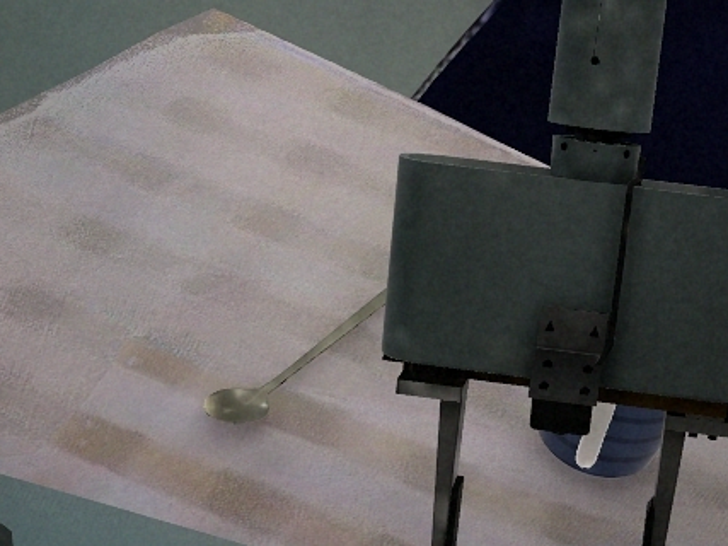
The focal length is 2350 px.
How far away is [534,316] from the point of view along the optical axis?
949 millimetres

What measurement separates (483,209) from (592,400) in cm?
9.1

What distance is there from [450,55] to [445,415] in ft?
2.577

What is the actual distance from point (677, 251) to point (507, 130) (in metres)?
0.763

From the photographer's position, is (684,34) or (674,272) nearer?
(674,272)

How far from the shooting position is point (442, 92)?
1726 millimetres

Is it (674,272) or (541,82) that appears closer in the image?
(674,272)

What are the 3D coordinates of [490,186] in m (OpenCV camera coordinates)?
(0.051, -0.035, 0.945)

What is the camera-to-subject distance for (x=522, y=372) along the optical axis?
0.953 metres

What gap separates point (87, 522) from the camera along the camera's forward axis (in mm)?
972

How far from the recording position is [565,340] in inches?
37.23

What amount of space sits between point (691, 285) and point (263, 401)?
0.918ft

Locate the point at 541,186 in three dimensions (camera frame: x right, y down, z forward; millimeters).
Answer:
(71, -35, 942)

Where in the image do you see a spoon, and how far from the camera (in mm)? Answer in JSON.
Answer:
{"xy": [251, 405], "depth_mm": 1144}

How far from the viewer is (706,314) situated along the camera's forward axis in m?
0.940

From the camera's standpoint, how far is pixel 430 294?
95.4 centimetres

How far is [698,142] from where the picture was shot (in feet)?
5.264

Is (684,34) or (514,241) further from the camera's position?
(684,34)
